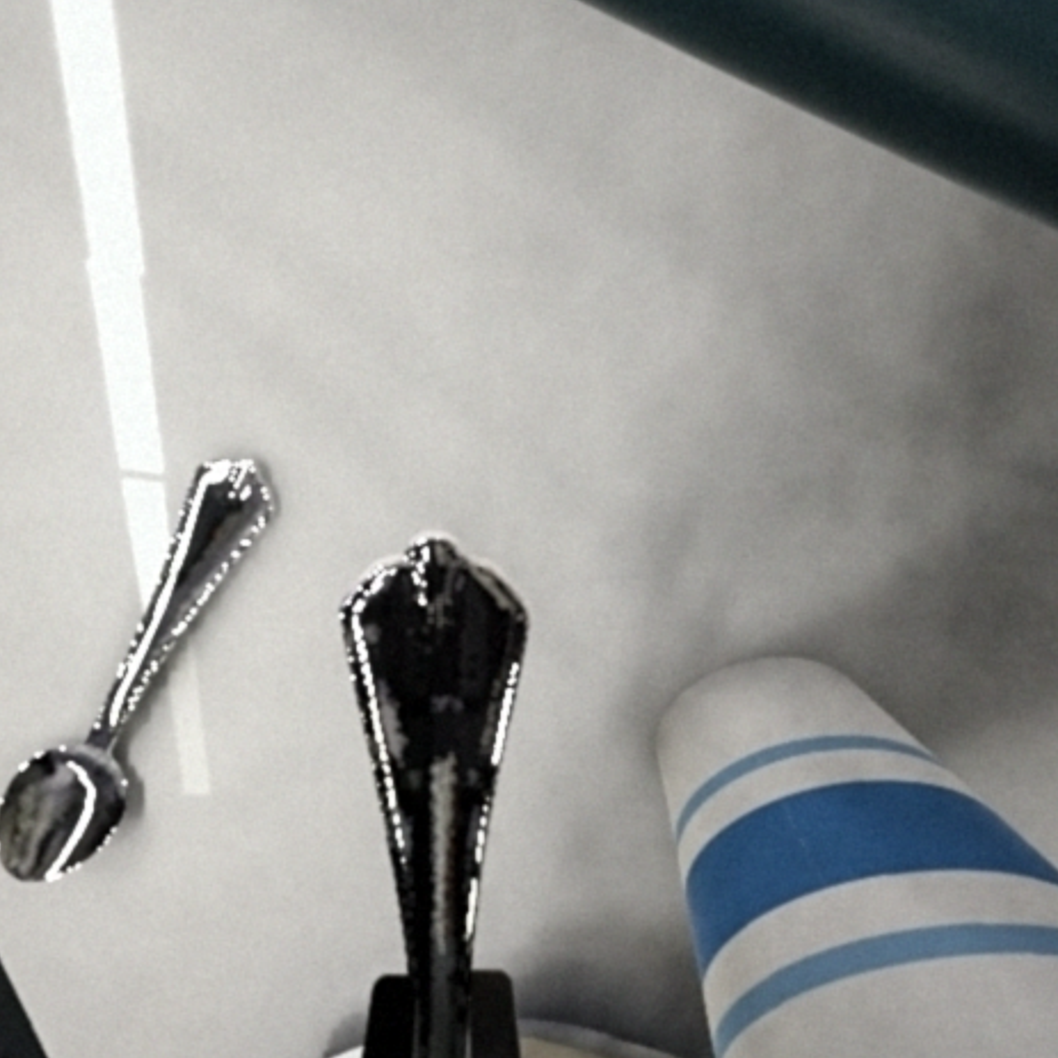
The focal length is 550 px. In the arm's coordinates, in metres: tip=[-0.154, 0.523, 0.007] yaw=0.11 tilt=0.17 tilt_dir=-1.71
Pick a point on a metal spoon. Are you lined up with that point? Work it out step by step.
Metal spoon: pixel (67, 803)
Spot straight below the gripper: (458, 675)
Gap right in the picture ≈ -0.133 m
Gap up in the picture ≈ -0.057 m
Picture right, in the arm's axes = (cos(yaw), sin(yaw)) = (cos(0.11), sin(0.11)) = (0.994, 0.110)
Picture up, in the arm's axes = (-sin(yaw), cos(yaw)) = (-0.110, 0.994)
Move = gap right × picture right + gap up × picture up = -0.133 × (0.994, 0.110) + (-0.057) × (-0.110, 0.994) = (-0.126, -0.071) m
Target = tip + move = (-0.154, 0.523) + (-0.126, -0.071) = (-0.280, 0.452) m
Length of the move = √((-0.126)² + (-0.071)²) = 0.145 m
Lined up (within 0.02 m)? 0.145 ≥ 0.02, so no
